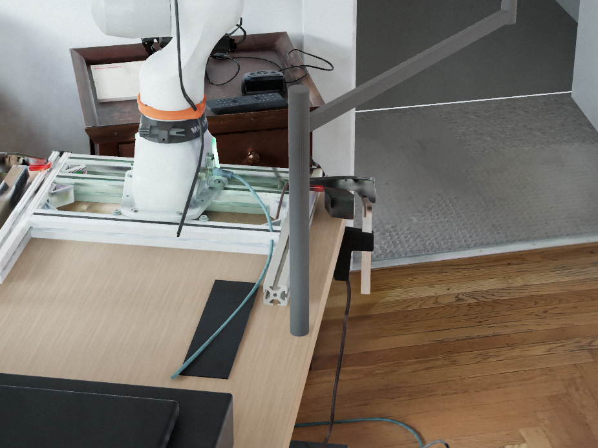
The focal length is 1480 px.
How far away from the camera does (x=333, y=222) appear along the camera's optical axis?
260.8 cm

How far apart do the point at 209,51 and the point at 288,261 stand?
39.5cm

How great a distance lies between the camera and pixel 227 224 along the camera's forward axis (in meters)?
2.521

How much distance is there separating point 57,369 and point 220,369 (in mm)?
243

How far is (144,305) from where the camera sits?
236.2cm

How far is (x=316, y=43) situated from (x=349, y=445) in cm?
96.7

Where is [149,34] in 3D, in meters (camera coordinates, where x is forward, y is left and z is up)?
(2.480, 0.250, 0.317)

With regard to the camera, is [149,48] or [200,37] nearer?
[200,37]

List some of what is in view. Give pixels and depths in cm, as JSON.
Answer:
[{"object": "dark gray remote", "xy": [274, 101], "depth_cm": 315.2}]

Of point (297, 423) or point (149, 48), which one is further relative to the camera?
point (297, 423)

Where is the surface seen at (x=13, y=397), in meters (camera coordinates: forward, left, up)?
(1.946, 0.375, -0.228)

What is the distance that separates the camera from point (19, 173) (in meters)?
2.671

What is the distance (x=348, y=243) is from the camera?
8.786 ft

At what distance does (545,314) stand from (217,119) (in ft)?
3.534

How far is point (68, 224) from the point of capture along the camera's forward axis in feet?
8.307

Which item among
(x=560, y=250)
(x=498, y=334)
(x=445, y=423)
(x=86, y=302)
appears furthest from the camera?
(x=560, y=250)

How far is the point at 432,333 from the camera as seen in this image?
11.793ft

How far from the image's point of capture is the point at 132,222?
252.6 centimetres
